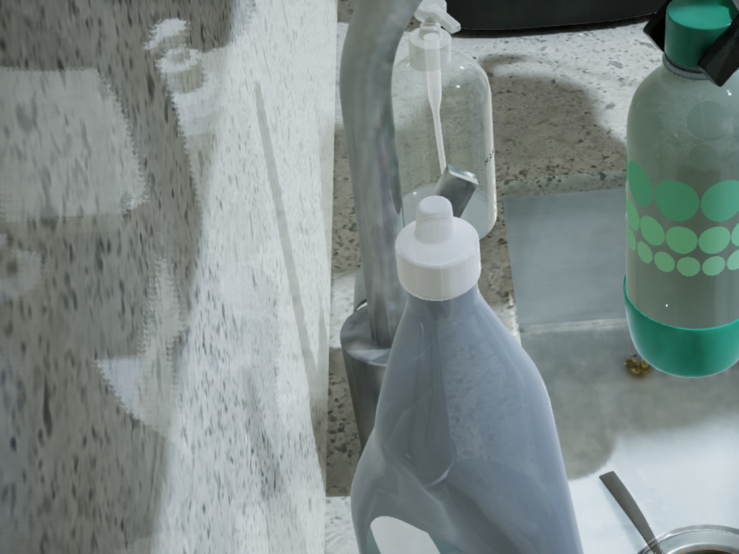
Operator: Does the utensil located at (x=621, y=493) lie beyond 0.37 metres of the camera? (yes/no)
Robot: Yes
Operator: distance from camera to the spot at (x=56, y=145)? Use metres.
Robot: 0.273 metres
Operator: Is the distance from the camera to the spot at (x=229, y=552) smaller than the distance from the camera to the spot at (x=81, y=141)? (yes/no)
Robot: No
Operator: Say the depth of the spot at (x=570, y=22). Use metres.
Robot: 1.086 metres
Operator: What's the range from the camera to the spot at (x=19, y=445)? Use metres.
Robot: 0.236 metres
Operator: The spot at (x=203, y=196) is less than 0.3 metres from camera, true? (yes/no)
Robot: No
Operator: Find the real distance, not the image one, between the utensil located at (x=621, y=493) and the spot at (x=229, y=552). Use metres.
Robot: 0.530 metres
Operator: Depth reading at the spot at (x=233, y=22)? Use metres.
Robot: 0.536 metres
